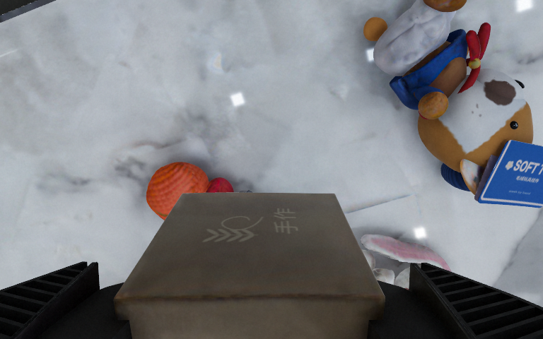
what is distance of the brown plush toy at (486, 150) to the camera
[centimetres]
The camera is 18.2 cm from the brown plush toy at (486, 150).
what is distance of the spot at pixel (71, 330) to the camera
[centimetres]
The camera is 6.7 cm from the spot at pixel (71, 330).
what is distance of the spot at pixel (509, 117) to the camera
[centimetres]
The camera is 17.9 cm from the spot at pixel (509, 117).
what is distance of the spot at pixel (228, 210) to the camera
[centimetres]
The camera is 10.9 cm from the spot at pixel (228, 210).
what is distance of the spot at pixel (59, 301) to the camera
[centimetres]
The camera is 7.2 cm from the spot at pixel (59, 301).
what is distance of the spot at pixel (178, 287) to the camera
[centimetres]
The camera is 7.3 cm from the spot at pixel (178, 287).
